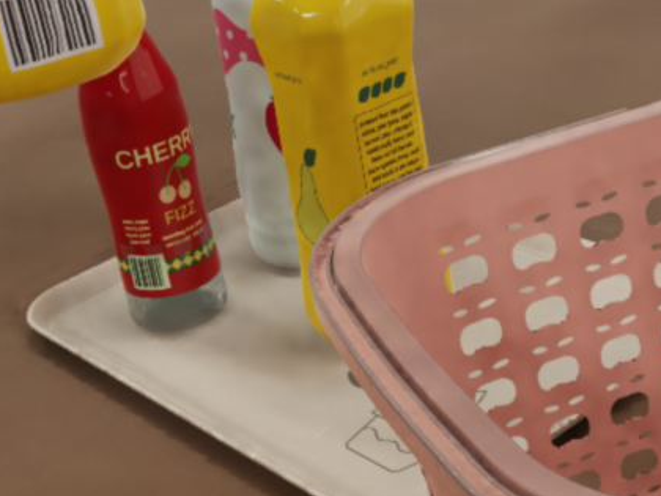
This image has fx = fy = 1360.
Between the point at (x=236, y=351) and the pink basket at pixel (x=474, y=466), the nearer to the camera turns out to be the pink basket at pixel (x=474, y=466).
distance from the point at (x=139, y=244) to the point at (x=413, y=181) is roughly 12 inches
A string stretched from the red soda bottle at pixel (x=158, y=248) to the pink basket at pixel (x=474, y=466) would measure 16 inches.
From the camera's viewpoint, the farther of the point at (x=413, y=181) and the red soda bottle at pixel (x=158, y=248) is the red soda bottle at pixel (x=158, y=248).
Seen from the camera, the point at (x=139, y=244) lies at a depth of 26 inches.
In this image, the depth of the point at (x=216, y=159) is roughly 35 inches.
